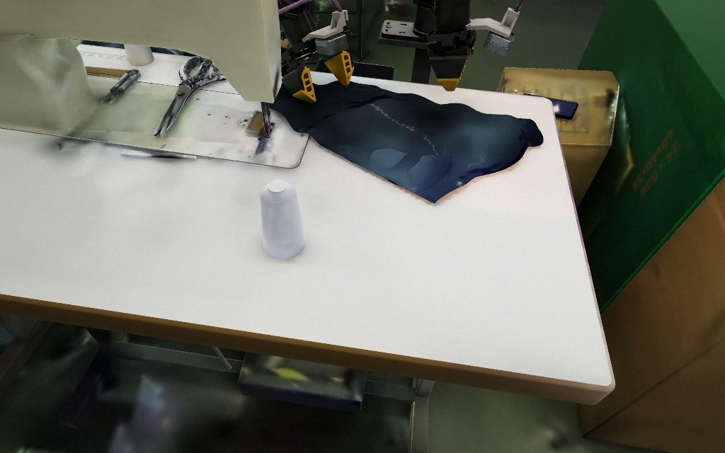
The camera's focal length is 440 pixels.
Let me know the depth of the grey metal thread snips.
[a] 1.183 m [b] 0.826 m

b

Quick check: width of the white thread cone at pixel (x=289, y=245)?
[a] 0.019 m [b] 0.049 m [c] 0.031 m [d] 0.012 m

b

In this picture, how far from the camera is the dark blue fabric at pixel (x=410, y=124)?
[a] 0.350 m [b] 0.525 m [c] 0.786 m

c

